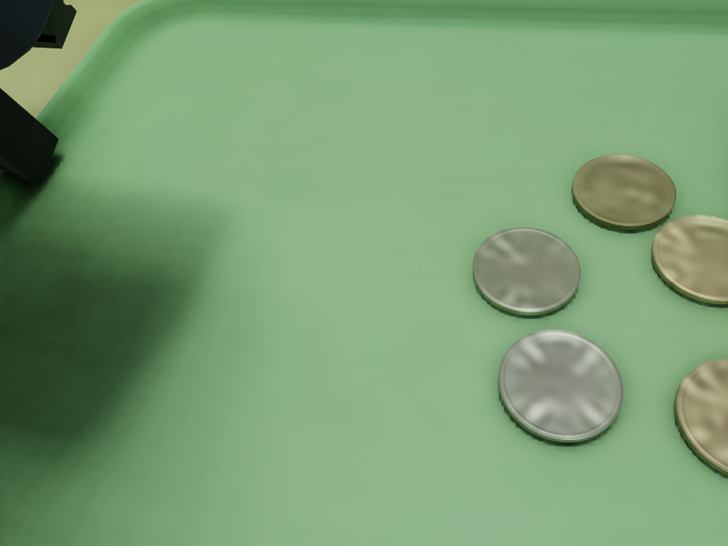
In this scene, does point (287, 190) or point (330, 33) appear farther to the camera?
point (330, 33)

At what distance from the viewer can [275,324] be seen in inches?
5.44

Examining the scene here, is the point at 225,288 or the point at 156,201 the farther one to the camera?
the point at 156,201

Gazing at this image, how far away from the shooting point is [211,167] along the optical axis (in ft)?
0.56

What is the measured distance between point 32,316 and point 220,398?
5.7 cm

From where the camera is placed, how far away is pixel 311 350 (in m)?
0.13

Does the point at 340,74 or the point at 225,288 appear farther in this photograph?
the point at 340,74

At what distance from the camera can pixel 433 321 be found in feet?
0.44

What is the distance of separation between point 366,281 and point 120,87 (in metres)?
0.12

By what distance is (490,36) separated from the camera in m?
0.19

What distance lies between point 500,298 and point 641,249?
3.6 centimetres

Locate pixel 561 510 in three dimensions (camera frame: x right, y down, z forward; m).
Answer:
(0.036, 0.043, 0.108)

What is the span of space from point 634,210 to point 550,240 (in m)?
0.02

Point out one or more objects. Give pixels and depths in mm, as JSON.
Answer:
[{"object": "silver token", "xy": [534, 376], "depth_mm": 121}]

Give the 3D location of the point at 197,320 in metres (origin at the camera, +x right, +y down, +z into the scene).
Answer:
(-0.039, 0.011, 0.141)

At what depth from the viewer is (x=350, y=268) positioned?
0.14 metres

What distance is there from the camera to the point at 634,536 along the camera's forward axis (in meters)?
0.10

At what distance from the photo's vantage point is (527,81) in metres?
0.18
